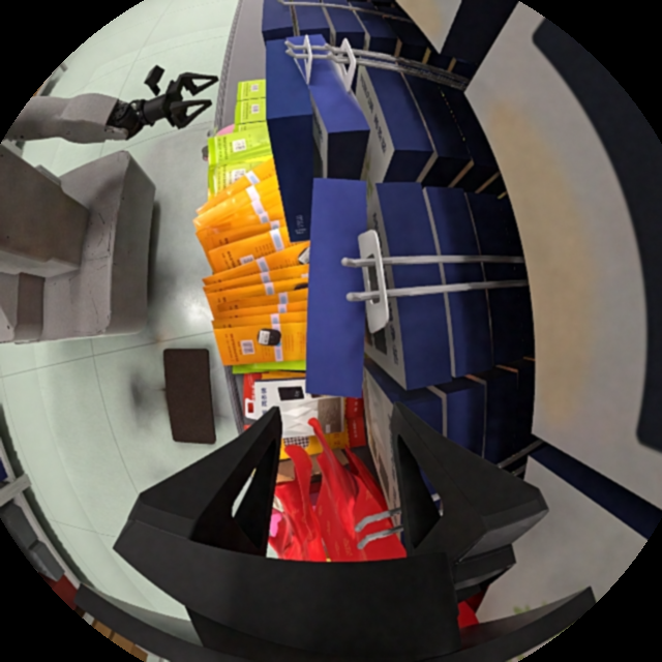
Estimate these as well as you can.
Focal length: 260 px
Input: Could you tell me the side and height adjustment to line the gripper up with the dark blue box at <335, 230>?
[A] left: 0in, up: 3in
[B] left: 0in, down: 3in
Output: A
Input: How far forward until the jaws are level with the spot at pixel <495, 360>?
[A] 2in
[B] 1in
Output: A
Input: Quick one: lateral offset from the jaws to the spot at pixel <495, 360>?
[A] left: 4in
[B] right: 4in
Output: B
